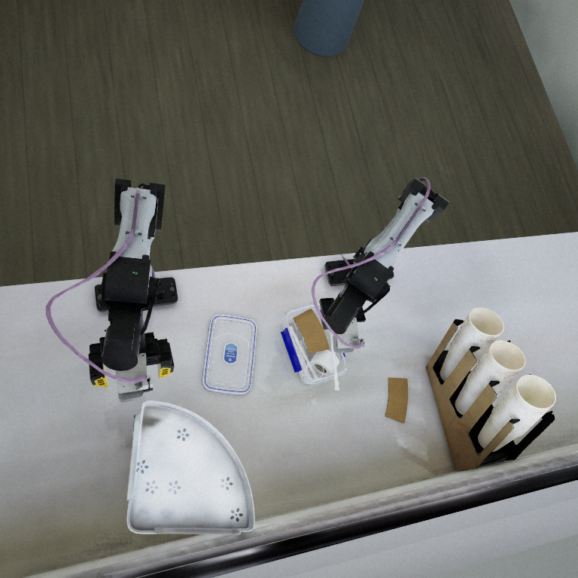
Work out how far the brown cup sleeve near <398, 392> is from the clear container lid near <231, 366>. No need to be exact.
=> It's about 0.5 m.
Is the separation between the white corner shelf near <196, 489> and the camera under 2 m?
=> yes
How far into the scene is the brown cup holder near <470, 451>, counting from the camera? No need to be exact.
=> 1.5 m or so.
What's the length of the vector from the white corner shelf near <196, 489> to the paper cup near <543, 397>? No need to be exact.
=> Somewhere around 0.8 m.
How far away does point <369, 144> sit from the point where this was shot? No need to be exact.
=> 2.9 m, roughly.
